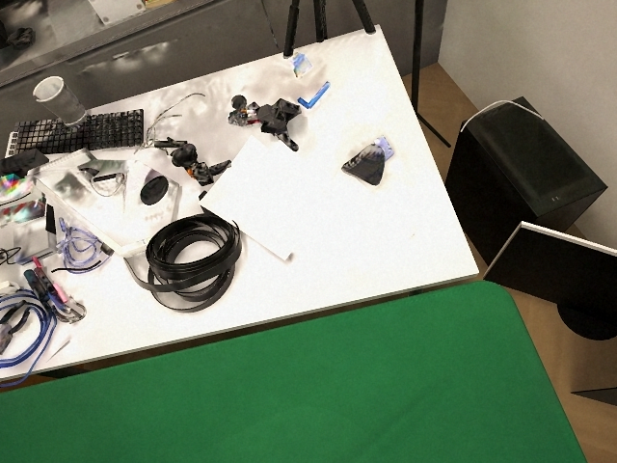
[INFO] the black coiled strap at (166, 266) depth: 83.2 centimeters
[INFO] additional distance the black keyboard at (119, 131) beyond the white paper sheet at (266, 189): 17.1 centimeters
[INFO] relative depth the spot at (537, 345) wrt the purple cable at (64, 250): 41.2 centimeters
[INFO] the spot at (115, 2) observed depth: 127.7 centimeters
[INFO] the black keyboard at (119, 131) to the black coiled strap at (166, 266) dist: 53.4 centimeters
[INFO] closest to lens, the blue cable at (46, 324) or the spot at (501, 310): the spot at (501, 310)
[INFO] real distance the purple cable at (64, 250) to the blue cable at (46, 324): 18.1 centimeters
